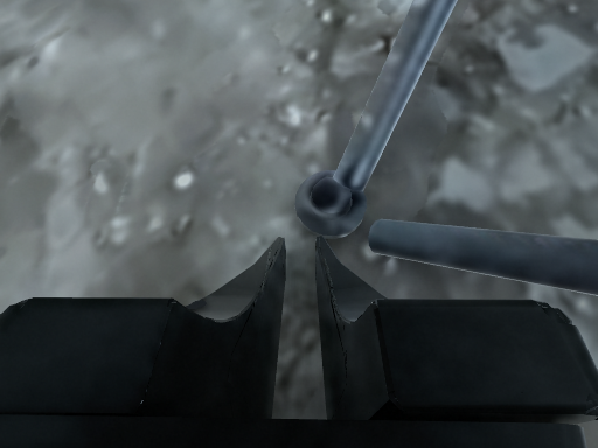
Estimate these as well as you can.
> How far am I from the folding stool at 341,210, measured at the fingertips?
~23mm.
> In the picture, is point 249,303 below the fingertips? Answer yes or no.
Yes.
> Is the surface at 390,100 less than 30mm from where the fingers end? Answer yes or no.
No.
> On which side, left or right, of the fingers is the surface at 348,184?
Right.
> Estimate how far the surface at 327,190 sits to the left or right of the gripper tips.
12mm to the right.
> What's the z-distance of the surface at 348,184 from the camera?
~150mm.
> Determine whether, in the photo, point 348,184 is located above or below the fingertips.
Above.
